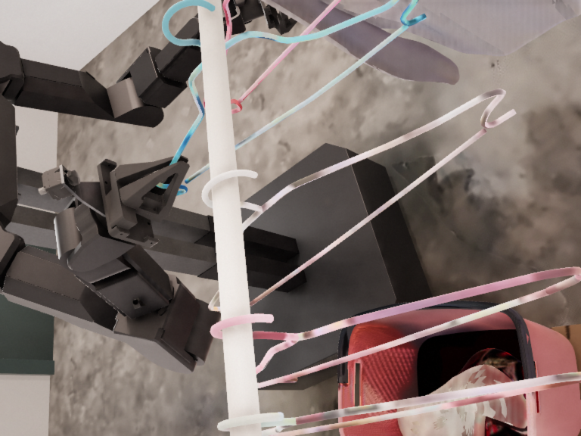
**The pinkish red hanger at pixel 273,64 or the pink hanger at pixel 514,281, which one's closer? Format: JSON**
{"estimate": "pink hanger"}

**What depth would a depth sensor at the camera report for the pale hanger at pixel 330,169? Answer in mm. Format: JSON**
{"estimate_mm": 490}

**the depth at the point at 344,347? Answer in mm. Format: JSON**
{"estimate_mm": 1284}

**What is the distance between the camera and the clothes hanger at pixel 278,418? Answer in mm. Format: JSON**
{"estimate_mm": 398}

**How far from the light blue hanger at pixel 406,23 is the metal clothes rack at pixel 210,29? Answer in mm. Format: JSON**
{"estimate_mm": 204}

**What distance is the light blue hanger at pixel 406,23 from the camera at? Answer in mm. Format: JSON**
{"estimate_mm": 602}

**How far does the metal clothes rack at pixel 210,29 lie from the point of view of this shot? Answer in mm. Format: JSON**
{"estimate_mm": 516}

